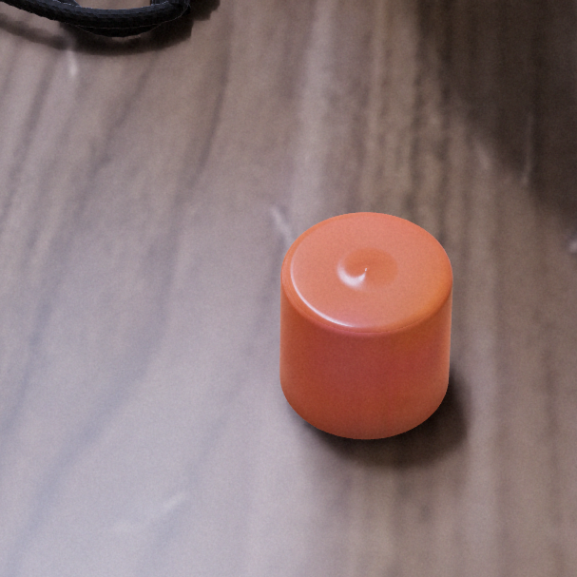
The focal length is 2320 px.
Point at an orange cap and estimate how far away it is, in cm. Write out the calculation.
Position in the image: (366, 335)
Edges: (364, 439), (367, 212)
Size in pixels = sqrt((367 - 364)^2 + (439 - 212)^2) = 227 px
Actual size ≈ 3.6 cm
Depth = focal length * actual size / size in pixels = 2320 * 3.6 / 227 = 36.8 cm
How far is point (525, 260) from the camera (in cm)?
39.1
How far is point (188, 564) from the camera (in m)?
0.35
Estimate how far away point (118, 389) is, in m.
0.37
